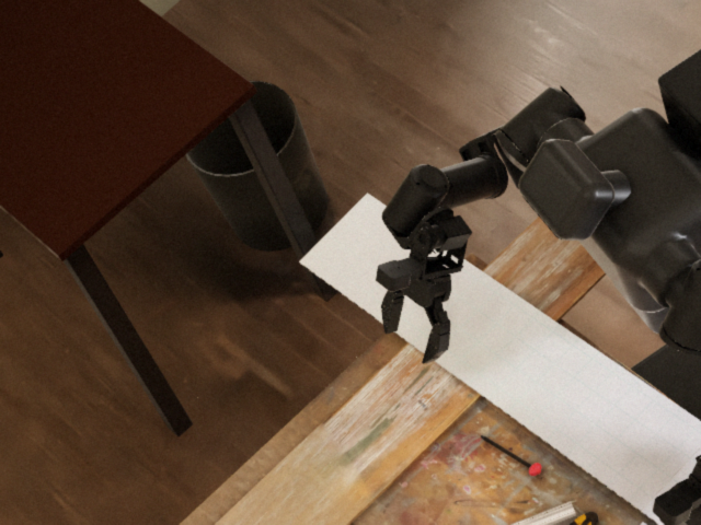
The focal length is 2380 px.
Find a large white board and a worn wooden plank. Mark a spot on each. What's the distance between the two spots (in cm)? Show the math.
Large white board: at (574, 377), depth ~ 429.9 cm
Worn wooden plank: at (424, 398), depth ~ 436.7 cm
Difference across the image ~ 27.2 cm
Depth difference = 436.7 - 429.9 = 6.8 cm
Distance = sqrt(difference across the image**2 + depth difference**2) = sqrt(27.2**2 + 6.8**2) = 28.0 cm
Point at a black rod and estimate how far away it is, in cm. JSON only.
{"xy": [537, 470], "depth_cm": 421.0}
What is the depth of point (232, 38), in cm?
605.4
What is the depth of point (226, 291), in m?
5.591
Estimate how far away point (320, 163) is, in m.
5.734
